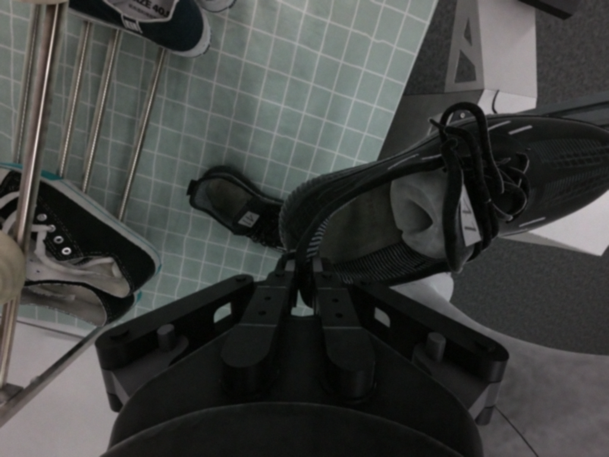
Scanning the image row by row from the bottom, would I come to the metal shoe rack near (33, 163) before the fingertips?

No.

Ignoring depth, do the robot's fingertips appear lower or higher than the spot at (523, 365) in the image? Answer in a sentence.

The robot's fingertips are higher in the image.

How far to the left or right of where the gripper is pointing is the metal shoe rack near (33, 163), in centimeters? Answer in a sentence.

Lining my fingers up with the metal shoe rack near (33, 163) takes a sideways move of 25.5 cm to the left.

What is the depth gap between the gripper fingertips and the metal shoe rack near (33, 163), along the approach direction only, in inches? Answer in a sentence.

In the gripper's forward direction, the gap from the tips to the metal shoe rack near (33, 163) measures 3.0 in.

